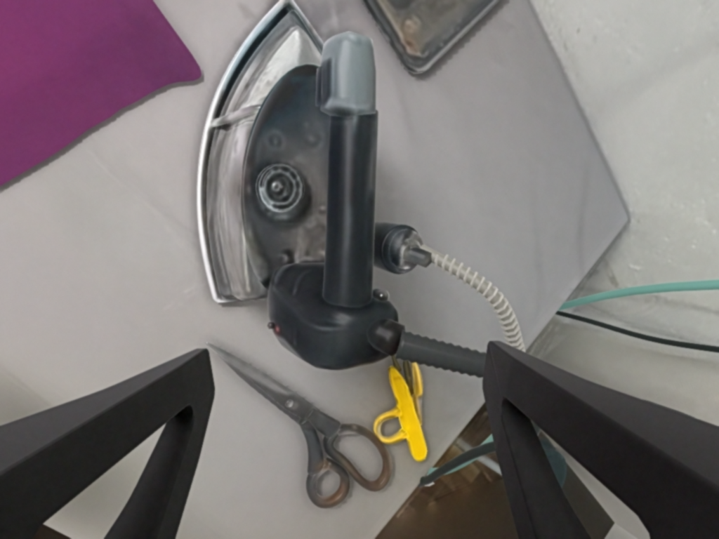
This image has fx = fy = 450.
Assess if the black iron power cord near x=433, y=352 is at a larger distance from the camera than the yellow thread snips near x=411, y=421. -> Nope.
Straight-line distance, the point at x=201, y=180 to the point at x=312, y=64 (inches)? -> ~4 in
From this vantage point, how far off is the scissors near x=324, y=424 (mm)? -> The depth is 399 mm.
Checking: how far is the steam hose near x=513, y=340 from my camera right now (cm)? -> The steam hose near x=513, y=340 sits about 27 cm away.
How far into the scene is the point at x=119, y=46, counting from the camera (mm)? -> 294 mm.
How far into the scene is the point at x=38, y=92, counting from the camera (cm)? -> About 28 cm from the camera.
